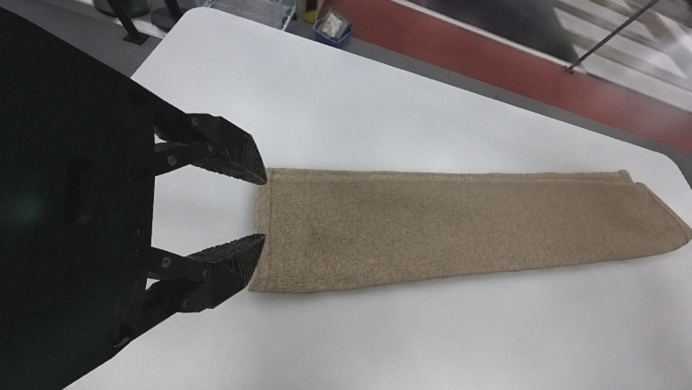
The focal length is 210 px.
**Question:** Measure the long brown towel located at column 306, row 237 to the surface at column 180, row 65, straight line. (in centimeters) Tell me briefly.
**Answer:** roughly 34.3 cm

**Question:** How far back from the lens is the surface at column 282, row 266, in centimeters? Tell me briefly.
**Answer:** 23.7 cm or so.

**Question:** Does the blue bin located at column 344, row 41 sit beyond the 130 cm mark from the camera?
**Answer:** yes

